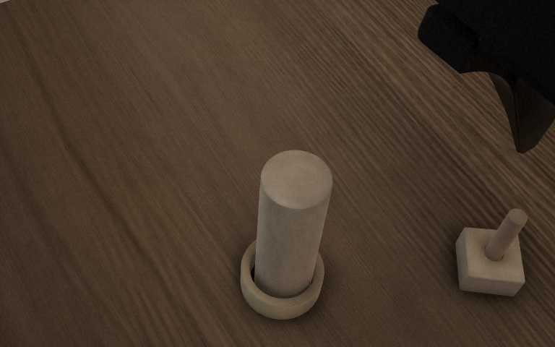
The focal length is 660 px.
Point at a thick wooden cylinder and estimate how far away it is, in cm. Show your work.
Pixel: (290, 266)
Edges: (257, 222), (323, 226)
Size in pixels = √((323 - 257)² + (226 - 222)²) = 66 px
Physical size ≈ 2.8 cm
Distance from the camera = focal length × physical size / size in pixels = 660 × 2.8 / 66 = 28.0 cm
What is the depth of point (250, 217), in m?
0.36
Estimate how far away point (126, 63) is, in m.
0.42
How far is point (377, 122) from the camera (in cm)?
40.8
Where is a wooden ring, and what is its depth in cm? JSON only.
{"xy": [293, 308], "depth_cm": 31.8}
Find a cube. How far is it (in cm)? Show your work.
Pixel: (512, 268)
Edges: (456, 259), (522, 264)
Size in pixels = √((522 - 456)² + (264 - 259)²) = 66 px
Physical size ≈ 3.3 cm
Distance from the camera = focal length × physical size / size in pixels = 660 × 3.3 / 66 = 33.0 cm
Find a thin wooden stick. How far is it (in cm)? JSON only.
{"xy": [496, 246], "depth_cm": 32.6}
